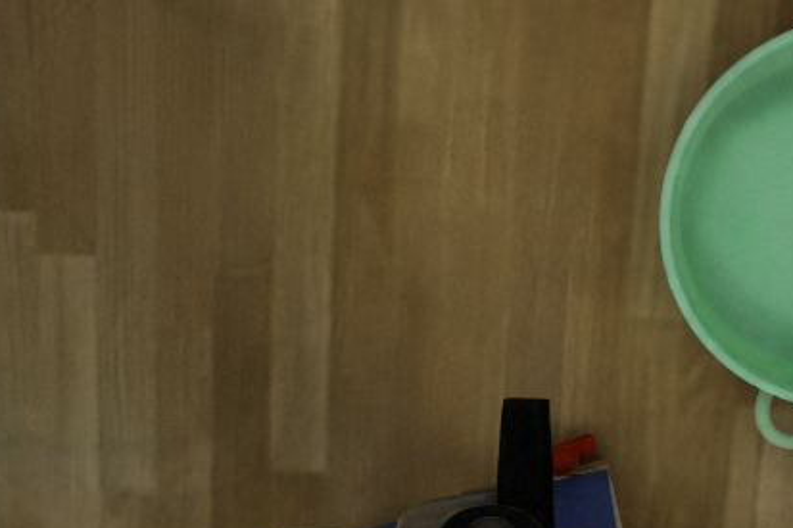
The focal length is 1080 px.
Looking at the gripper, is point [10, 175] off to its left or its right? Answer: Point [10, 175]? left.
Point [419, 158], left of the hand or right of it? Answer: Confirmed: left.
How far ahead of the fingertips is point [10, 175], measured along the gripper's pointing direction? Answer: Around 13 in to go.
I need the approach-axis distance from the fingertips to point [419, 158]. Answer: 13 in.
